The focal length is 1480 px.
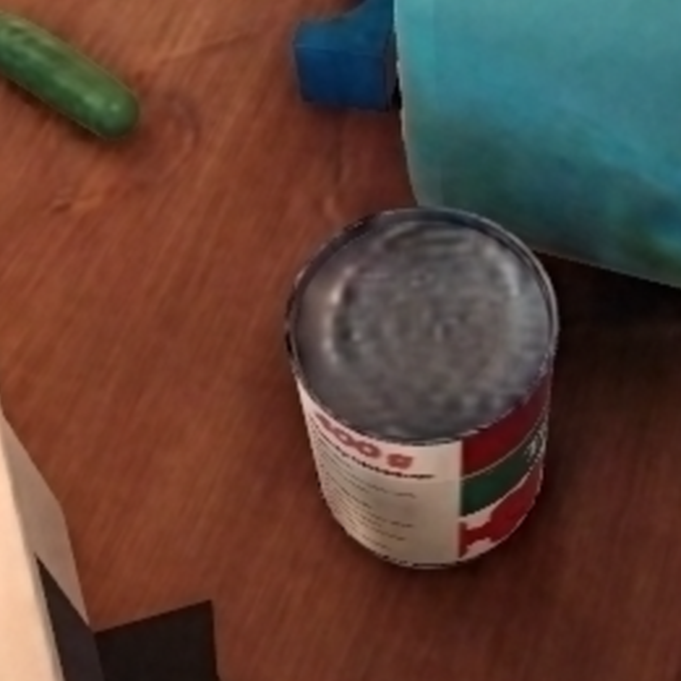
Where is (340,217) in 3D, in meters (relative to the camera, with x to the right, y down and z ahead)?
(0.000, -0.038, 0.460)

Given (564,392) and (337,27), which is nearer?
(564,392)

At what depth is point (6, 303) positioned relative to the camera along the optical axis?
45.4cm

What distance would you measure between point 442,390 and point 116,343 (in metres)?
0.14

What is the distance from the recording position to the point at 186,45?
19.63 inches

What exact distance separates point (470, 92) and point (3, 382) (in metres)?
0.17

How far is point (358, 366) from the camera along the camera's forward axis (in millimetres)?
346

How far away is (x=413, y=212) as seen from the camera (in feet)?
1.19

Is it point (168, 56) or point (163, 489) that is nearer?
point (163, 489)

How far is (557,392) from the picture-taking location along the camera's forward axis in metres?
0.42

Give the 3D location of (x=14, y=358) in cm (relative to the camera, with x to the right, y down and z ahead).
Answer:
(-9.8, 0.5, 44.5)

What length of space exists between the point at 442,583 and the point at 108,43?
22.2 centimetres

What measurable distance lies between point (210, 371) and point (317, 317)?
0.299 feet

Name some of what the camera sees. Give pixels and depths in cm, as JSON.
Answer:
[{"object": "green cucumber", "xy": [84, 92], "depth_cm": 46.9}]

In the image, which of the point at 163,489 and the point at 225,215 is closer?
the point at 163,489

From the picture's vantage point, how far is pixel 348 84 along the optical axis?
1.538ft

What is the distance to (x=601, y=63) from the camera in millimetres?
337

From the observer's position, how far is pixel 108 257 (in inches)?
18.10
